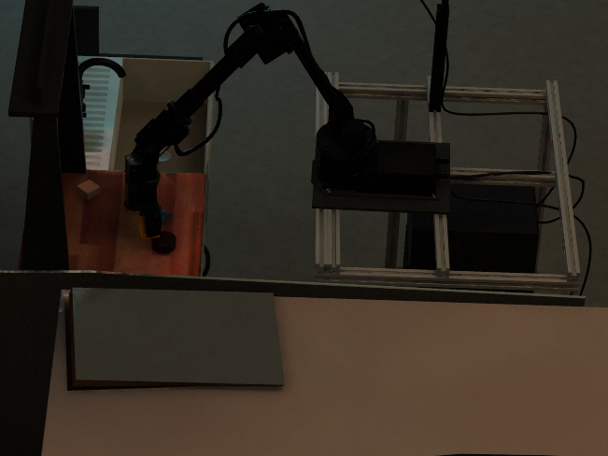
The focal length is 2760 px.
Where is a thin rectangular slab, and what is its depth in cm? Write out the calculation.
Location: (224, 329)
Endpoints: (65, 339), (278, 335)
Apparent span = sqrt((278 - 65)**2 + (339 - 335)**2) = 213 px
Actual span ~ 31.1 cm
Depth = focal length * actual span / apparent span = 2760 * 31.1 / 213 = 403.0 cm
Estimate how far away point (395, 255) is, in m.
5.049
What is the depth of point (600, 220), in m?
5.525
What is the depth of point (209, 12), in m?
6.038
